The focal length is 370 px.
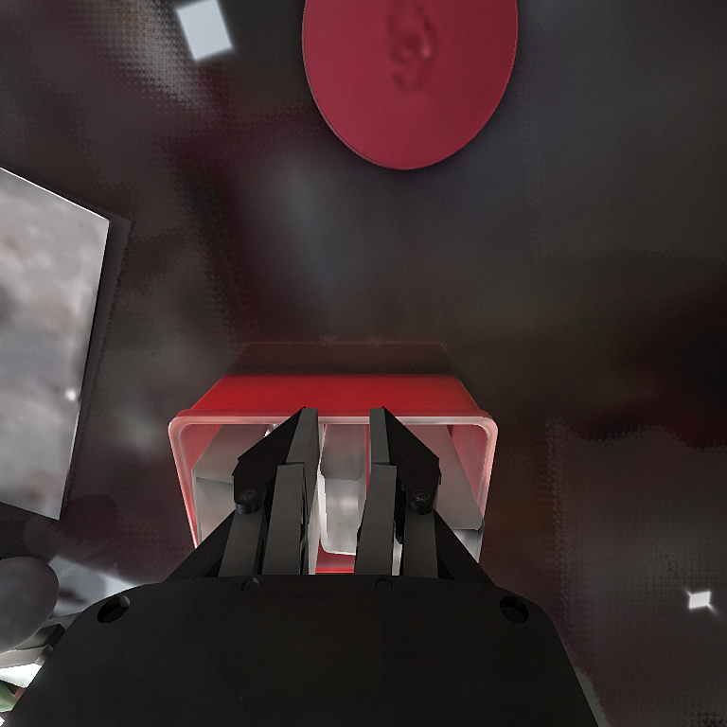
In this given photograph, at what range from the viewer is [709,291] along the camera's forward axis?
7.68 inches

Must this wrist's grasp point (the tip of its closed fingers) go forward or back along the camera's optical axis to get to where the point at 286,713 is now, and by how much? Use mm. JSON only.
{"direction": "back", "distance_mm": 108}

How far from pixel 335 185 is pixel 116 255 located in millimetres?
117

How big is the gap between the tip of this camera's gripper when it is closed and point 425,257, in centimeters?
10.0

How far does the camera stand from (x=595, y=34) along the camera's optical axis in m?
0.154

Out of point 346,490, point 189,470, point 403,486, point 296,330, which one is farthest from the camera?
point 296,330

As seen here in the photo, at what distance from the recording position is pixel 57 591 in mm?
248

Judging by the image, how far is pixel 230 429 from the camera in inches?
7.05

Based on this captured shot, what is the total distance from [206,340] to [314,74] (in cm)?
13.7

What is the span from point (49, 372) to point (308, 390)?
148mm

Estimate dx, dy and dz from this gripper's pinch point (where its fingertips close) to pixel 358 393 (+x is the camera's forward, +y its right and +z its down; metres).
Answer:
(0.027, 0.006, -0.016)

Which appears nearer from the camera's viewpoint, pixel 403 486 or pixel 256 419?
pixel 403 486

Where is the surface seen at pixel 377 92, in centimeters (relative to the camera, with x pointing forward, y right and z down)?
(15.9, 0.6, -11.7)

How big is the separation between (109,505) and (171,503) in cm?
4.3

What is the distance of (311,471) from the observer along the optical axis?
0.138 metres

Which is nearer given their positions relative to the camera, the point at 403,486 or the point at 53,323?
the point at 403,486

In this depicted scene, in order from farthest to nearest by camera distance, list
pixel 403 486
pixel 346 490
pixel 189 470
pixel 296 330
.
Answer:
1. pixel 296 330
2. pixel 189 470
3. pixel 346 490
4. pixel 403 486

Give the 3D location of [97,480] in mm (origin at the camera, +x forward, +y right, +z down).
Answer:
(241, -175, 77)

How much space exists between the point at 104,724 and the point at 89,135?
0.700 ft

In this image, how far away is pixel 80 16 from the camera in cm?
15.2

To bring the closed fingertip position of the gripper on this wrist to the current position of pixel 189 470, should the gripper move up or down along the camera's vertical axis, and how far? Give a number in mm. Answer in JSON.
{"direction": "down", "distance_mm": 20}

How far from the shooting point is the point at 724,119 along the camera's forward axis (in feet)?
0.544

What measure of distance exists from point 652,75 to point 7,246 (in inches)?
12.18

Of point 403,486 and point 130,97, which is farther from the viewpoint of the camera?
point 130,97

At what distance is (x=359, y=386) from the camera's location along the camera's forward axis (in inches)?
7.60

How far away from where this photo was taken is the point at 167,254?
0.188 m

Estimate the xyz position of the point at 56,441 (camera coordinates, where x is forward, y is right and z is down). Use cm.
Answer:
(22.4, -18.7, 4.7)
